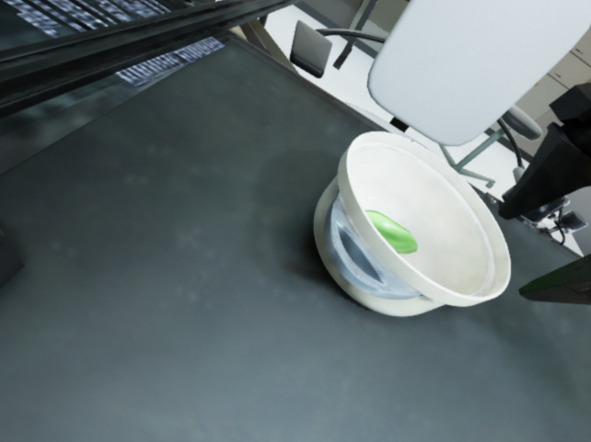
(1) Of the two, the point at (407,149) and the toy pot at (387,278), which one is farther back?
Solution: The point at (407,149), I'd say.
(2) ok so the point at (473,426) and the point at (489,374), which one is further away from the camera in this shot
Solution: The point at (489,374) is the farther one.
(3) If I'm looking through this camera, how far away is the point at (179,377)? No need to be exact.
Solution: Somewhere near 0.12 meters.
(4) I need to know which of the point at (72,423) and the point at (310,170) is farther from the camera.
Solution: the point at (310,170)
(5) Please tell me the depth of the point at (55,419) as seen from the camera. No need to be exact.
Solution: That's 0.10 meters.
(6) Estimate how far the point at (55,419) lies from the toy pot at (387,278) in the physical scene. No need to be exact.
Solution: Estimated: 0.13 meters.
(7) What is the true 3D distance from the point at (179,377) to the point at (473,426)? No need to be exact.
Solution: Straight line: 0.16 meters.
